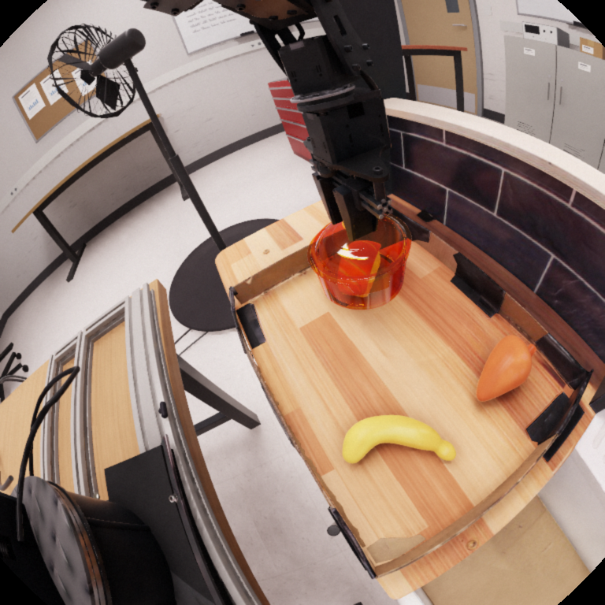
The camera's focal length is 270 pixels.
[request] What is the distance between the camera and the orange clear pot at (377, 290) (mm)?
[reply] Depth: 189mm.
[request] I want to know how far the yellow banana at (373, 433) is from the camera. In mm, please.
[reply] The camera is 147mm from the yellow banana at (373, 433).
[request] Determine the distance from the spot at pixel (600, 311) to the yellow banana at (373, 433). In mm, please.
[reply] roughly 204mm
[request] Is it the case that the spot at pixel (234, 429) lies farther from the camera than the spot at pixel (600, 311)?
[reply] yes
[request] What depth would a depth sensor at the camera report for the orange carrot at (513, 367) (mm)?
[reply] Its depth is about 132mm.
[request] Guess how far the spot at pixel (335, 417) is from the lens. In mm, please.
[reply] Approximately 178mm.
